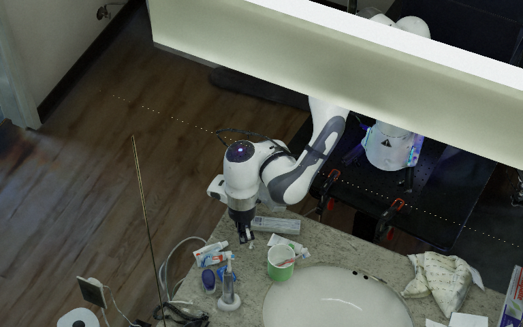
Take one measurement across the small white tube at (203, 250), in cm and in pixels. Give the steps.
Physical size ~ 8.5 cm
Edge pixels: (193, 254), (222, 245)
Apparent size = sqrt((222 - 193)**2 + (254 - 245)**2) = 30 px
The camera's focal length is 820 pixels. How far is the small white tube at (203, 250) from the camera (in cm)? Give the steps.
Distance from the camera = focal length * physical size / apparent size = 820 * 8.5 / 30 = 232.3 cm
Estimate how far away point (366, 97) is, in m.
1.07
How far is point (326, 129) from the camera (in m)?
1.91
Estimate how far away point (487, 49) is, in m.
2.60
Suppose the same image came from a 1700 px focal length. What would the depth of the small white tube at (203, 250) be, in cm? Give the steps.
Distance from the camera = focal length * physical size / apparent size = 1700 * 8.5 / 30 = 481.7 cm
